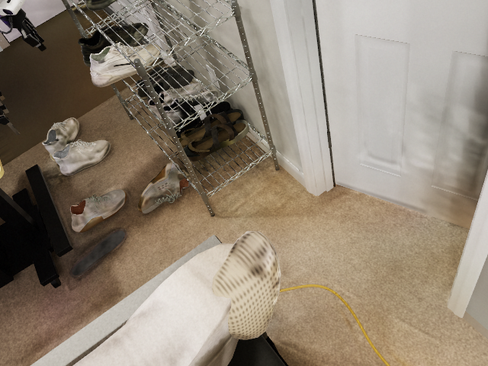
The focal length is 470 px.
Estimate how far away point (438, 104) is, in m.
1.41
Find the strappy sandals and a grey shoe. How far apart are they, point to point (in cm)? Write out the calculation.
Strappy sandals: pixel (207, 146), depth ≈ 216.5 cm
Grey shoe: pixel (90, 217), depth ≈ 223.0 cm
Offset in the image plane ≈ 64.5 cm
Depth offset = 223.0 − 216.5 = 6.5 cm
Distance = √(offset in the image plane² + depth offset²) = √(64.5² + 6.5²) = 64.8 cm
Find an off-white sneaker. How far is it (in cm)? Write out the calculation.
Pixel: (82, 159)
Edges: (58, 164), (108, 142)
Apparent size = √((108 − 58)² + (164 − 142)²) = 55 px
True size ≈ 28.0 cm
Distance = focal length × true size ÷ apparent size = 470 × 28.0 ÷ 55 = 239.3 cm
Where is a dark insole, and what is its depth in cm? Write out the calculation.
Pixel: (112, 245)
Edges: (70, 273), (126, 231)
Apparent size = √((126 − 70)² + (273 − 231)²) = 70 px
True size ≈ 31.0 cm
Distance = focal length × true size ÷ apparent size = 470 × 31.0 ÷ 70 = 208.1 cm
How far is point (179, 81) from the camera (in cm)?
246.6
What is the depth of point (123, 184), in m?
2.40
